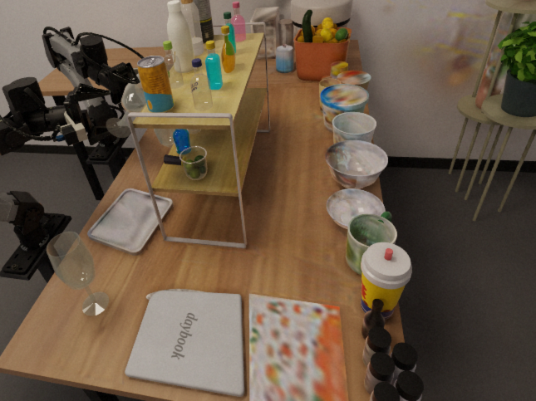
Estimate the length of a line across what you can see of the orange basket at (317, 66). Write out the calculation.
Real span ≈ 19.5 cm
Opposite edges: (295, 55), (347, 54)
Span in pixels = √((347 − 295)² + (55 − 54)²) = 52 px
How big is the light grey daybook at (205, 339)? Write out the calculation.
Real span ≈ 21.3 cm
Opposite edges: (139, 327), (243, 346)
Span in pixels = √((243 − 139)² + (346 − 327)²) = 106 px
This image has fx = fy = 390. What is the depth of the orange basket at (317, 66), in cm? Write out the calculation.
Depth = focal length × real span / span in pixels = 390 × 19.5 / 52 = 146.2 cm
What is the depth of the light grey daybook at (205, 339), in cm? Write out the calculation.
Depth = focal length × real span / span in pixels = 390 × 21.3 / 106 = 78.4 cm
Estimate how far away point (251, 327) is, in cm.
77.2
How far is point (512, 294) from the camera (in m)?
1.55
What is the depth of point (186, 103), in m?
0.83
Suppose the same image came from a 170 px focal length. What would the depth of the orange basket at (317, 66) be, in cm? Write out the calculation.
Depth = focal length × real span / span in pixels = 170 × 19.5 / 52 = 63.8 cm
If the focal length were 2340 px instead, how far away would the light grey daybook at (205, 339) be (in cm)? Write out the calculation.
Depth = focal length × real span / span in pixels = 2340 × 21.3 / 106 = 470.2 cm
